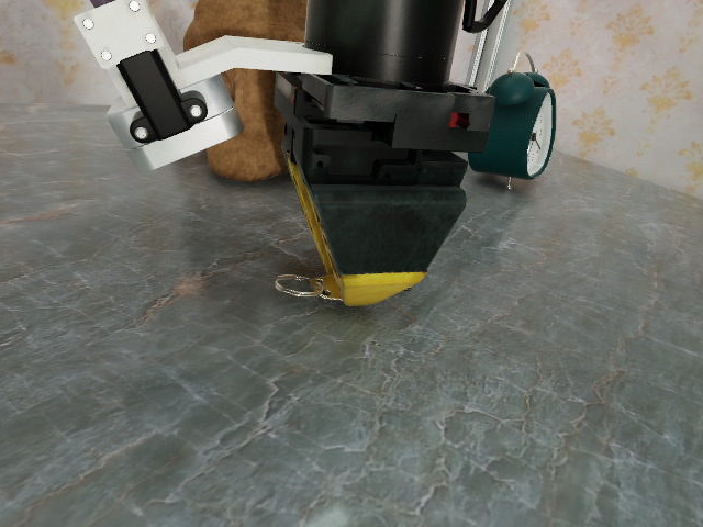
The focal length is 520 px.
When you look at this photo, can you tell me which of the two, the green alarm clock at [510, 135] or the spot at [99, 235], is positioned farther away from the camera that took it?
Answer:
The green alarm clock at [510, 135] is the farther one.
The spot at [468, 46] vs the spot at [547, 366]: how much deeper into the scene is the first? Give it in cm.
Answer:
The gap is 55.2 centimetres.
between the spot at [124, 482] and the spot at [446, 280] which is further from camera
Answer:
My answer is the spot at [446, 280].
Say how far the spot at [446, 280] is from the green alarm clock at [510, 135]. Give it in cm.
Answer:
Roughly 21.1 centimetres.
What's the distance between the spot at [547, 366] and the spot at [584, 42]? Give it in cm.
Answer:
Just about 62.3 centimetres.
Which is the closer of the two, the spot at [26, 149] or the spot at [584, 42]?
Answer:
Should be the spot at [26, 149].
